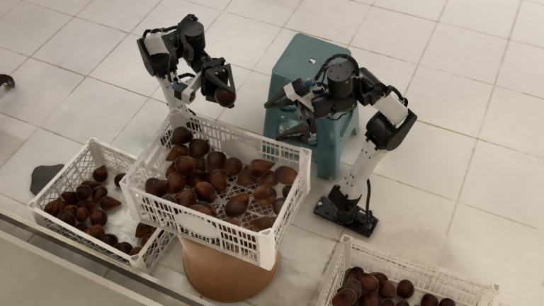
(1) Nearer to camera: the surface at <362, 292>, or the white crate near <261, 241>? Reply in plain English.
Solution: Between the surface at <362, 292> and the white crate near <261, 241>, the one that comes first in depth is the white crate near <261, 241>.
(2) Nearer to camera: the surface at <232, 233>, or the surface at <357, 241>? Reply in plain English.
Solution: Between the surface at <232, 233> and the surface at <357, 241>, the one that comes first in depth is the surface at <232, 233>.
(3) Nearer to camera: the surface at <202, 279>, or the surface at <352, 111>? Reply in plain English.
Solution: Between the surface at <202, 279> and the surface at <352, 111>, the one that comes first in depth is the surface at <202, 279>.
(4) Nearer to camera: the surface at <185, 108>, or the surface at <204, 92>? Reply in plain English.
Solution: Between the surface at <185, 108> and the surface at <204, 92>, the one that comes first in depth is the surface at <204, 92>.
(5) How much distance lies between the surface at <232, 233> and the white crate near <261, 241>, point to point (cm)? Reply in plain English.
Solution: The direct distance between the surface at <232, 233> and the white crate near <261, 241> works out to 11 cm.
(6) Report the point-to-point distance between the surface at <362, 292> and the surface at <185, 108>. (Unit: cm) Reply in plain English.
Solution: The estimated distance from the surface at <185, 108> to the surface at <362, 292> is 81 cm.
